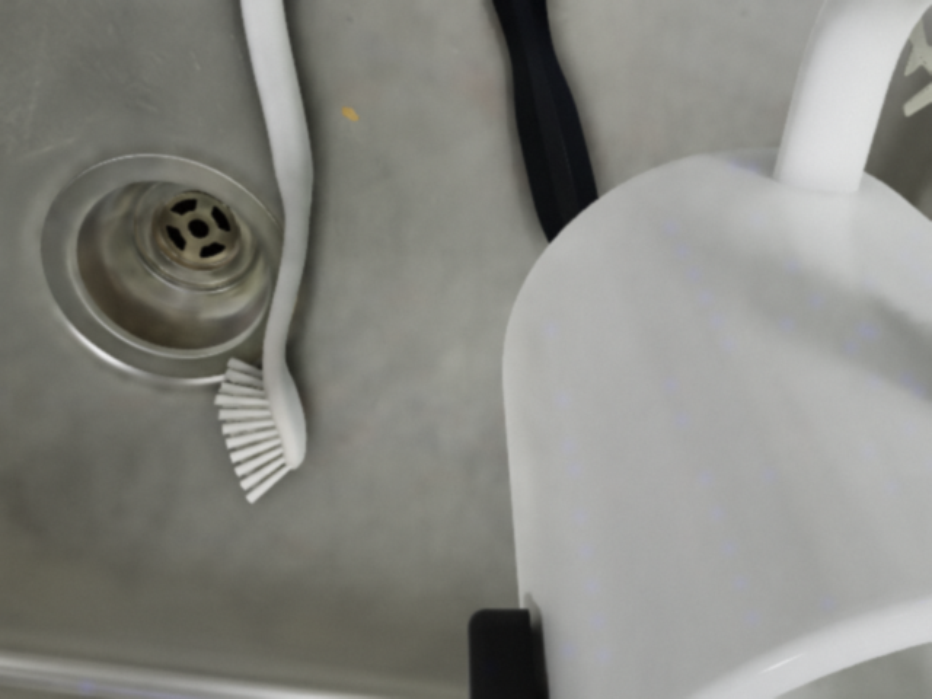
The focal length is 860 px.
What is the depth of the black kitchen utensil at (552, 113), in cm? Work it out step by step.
True size: about 2.4 cm
Opposite edges: (515, 123), (576, 108)
Size in pixels = sqrt((576 - 515)^2 + (123 - 108)^2) = 63 px
Depth = focal length * true size / size in pixels = 860 * 2.4 / 63 = 32.8 cm
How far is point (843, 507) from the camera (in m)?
0.07
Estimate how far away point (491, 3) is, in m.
0.32
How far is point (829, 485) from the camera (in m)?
0.08
